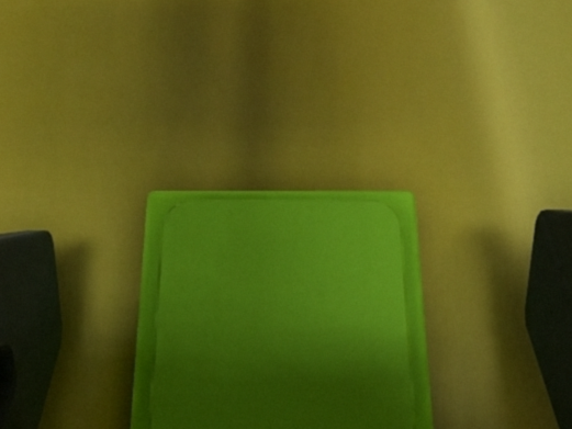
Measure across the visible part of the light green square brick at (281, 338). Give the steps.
Actual size ≈ 3.1 cm
Endpoints: (137, 338), (425, 338)
Apparent size = 425 - 137 = 288 px
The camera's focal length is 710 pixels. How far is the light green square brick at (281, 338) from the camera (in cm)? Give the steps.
Depth = focal length * actual size / apparent size = 710 * 3.1 / 288 = 7.6 cm
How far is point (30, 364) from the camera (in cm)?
7.4
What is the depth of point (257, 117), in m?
0.11
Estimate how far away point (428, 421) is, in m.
0.07
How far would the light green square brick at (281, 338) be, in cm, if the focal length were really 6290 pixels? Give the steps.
Depth = focal length * actual size / apparent size = 6290 * 3.1 / 288 = 67.7 cm
